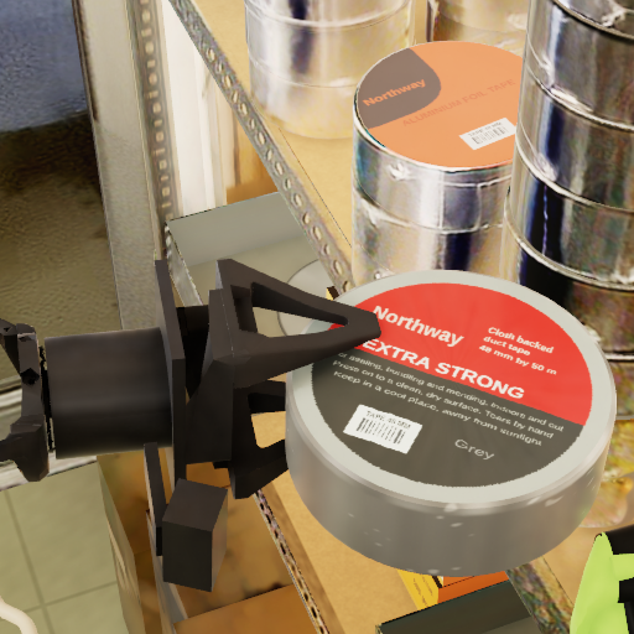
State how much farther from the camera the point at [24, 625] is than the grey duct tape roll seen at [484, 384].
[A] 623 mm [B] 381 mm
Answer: A
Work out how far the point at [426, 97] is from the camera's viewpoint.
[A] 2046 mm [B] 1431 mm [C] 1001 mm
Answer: C
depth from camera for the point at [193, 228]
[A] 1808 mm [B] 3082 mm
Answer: A
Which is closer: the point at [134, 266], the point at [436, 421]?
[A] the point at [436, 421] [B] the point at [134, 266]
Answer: A
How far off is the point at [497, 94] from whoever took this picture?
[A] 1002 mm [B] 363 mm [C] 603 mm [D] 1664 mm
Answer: A
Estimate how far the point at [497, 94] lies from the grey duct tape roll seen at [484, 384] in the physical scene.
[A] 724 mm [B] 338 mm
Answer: B
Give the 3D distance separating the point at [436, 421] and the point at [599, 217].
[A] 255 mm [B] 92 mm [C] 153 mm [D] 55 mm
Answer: C
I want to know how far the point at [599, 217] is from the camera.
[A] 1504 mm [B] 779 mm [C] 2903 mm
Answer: B
